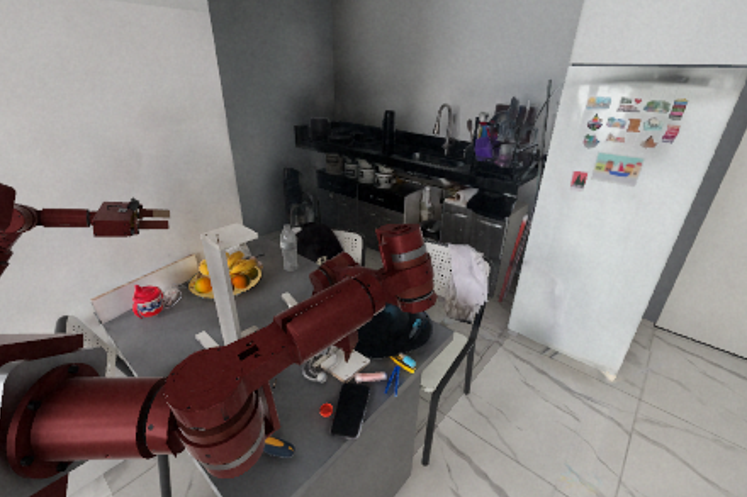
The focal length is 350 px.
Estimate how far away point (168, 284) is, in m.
1.433
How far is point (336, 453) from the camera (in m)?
0.856
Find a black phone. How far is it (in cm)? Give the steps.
Position in the image: (357, 401)
Edge pixels: (343, 439), (357, 383)
Span in the image = √((357 − 343)² + (439 − 383)²) = 58 px
Physical span ≈ 16.1 cm
Distance from the camera = focal length × physical span / span in the image = 350 × 16.1 / 58 = 97.2 cm
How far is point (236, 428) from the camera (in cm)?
41.2
